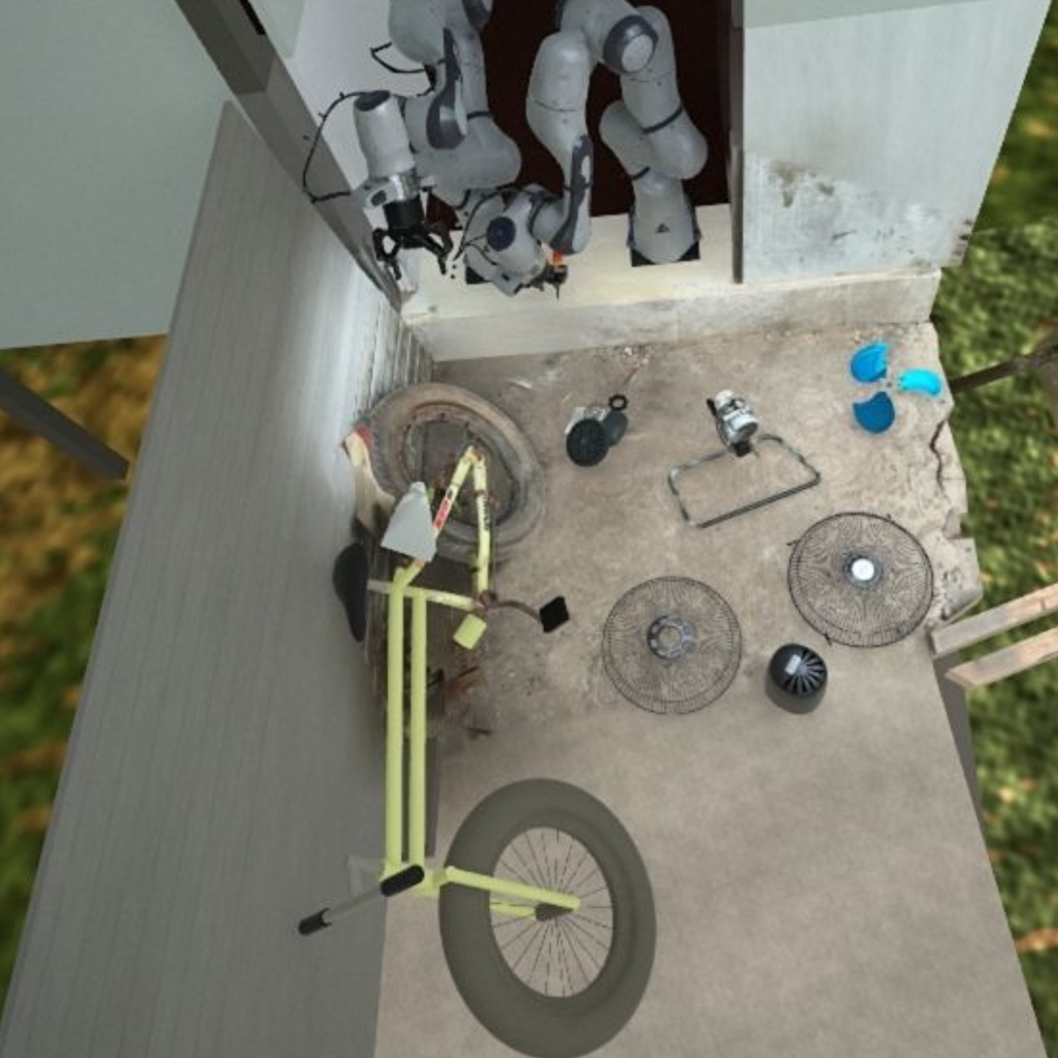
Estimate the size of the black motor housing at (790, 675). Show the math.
Physical span ≈ 13.3 cm
Endpoints: (768, 664), (825, 693)
Span in the image = sqrt((825 - 768)^2 + (693 - 664)^2) = 64 px
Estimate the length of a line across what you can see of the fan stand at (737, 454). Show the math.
Physical span ≈ 29.6 cm
Endpoints: (670, 488), (779, 434)
Span in the image = sqrt((779 - 670)^2 + (488 - 434)^2) = 122 px
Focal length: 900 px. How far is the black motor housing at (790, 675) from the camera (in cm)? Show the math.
Distance = focal length * physical span / span in the image = 900 * 13.3 / 64 = 187.0 cm
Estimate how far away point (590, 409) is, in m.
2.265
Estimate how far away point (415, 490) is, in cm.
177.4
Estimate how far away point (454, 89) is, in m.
1.689
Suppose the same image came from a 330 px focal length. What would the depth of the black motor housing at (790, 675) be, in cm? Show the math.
Distance = focal length * physical span / span in the image = 330 * 13.3 / 64 = 68.6 cm
